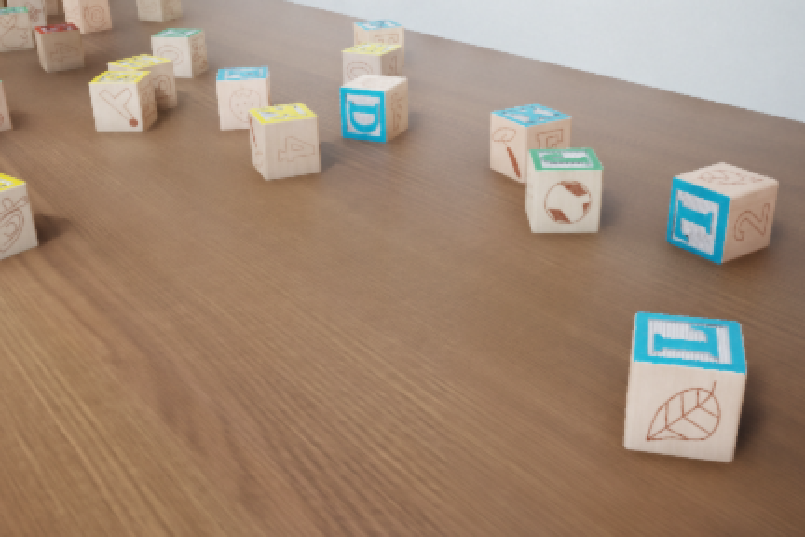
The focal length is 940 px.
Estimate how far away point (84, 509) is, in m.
0.253
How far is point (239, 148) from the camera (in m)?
0.530
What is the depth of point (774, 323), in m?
0.333
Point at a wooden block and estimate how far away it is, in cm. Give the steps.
Position in the image: (131, 109)
Edges: (91, 101), (154, 101)
Apparent size = 154 - 91 = 63 px
Actual size ≈ 3.7 cm
Depth = focal length · actual size / apparent size = 940 · 3.7 / 63 = 55.2 cm
